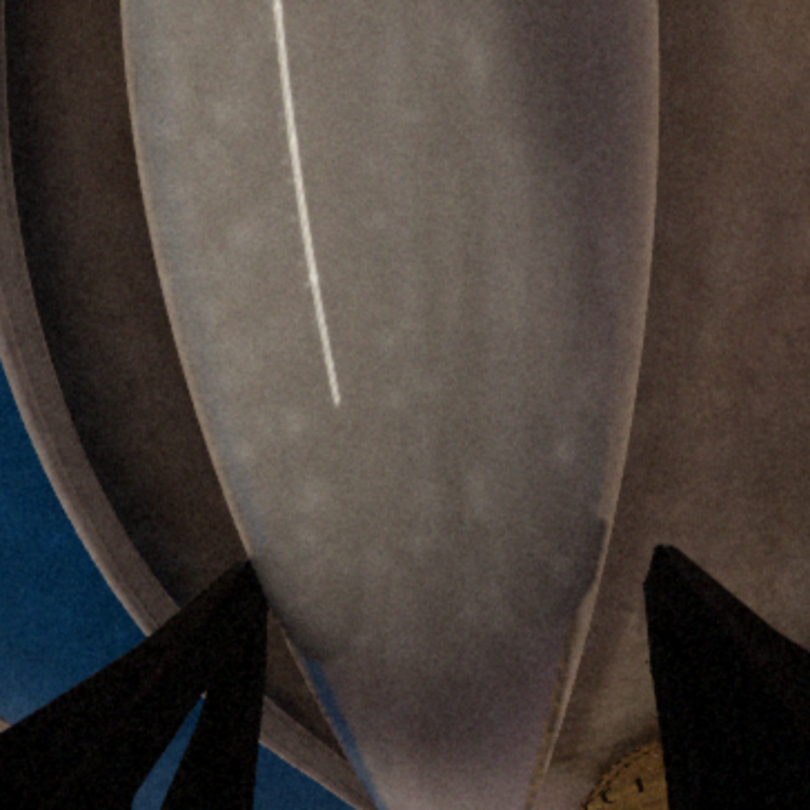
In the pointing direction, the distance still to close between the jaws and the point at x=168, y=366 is 3.2 cm.
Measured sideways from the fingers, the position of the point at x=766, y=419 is 9.4 cm to the right.
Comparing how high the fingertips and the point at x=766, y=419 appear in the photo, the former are lower.
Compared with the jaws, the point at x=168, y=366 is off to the left.
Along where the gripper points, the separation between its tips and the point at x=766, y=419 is 4.9 cm.
